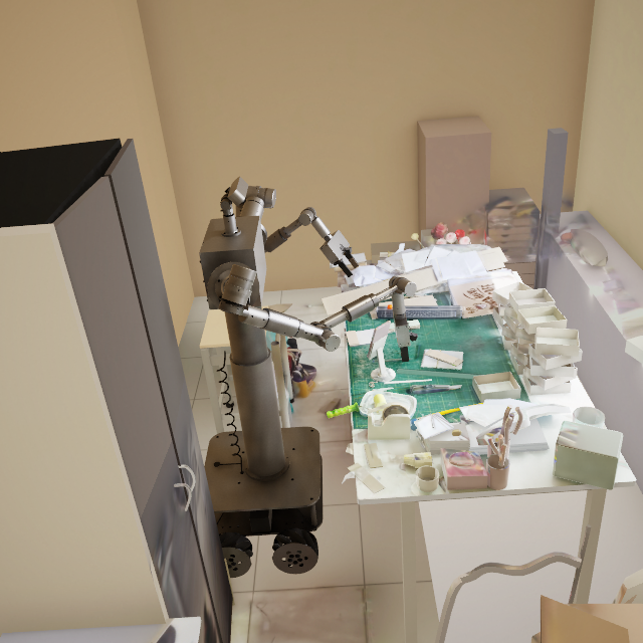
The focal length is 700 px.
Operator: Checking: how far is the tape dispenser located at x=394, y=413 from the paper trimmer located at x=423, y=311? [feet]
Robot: 2.5 feet
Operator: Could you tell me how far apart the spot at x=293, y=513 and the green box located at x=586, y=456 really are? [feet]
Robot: 4.3 feet
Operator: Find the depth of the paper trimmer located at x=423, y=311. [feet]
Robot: 9.4 feet
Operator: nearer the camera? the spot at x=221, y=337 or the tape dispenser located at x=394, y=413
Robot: the tape dispenser located at x=394, y=413
